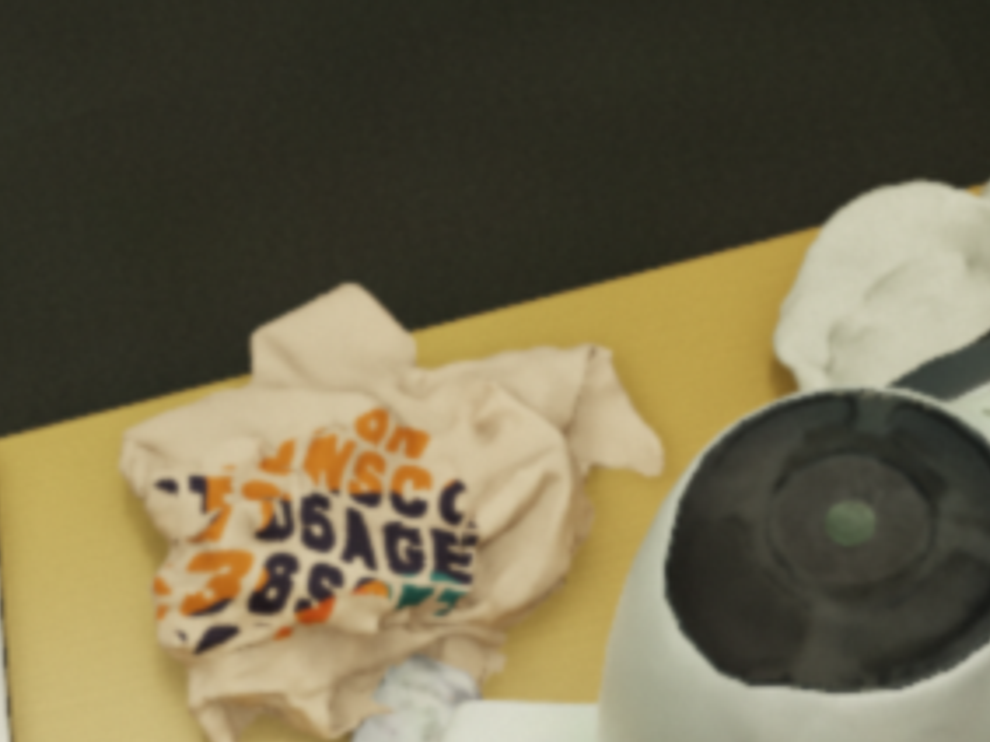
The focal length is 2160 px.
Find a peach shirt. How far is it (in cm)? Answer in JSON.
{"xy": [285, 533], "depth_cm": 92.2}
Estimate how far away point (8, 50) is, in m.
2.243
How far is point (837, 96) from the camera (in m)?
2.033
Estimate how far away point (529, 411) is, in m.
0.983
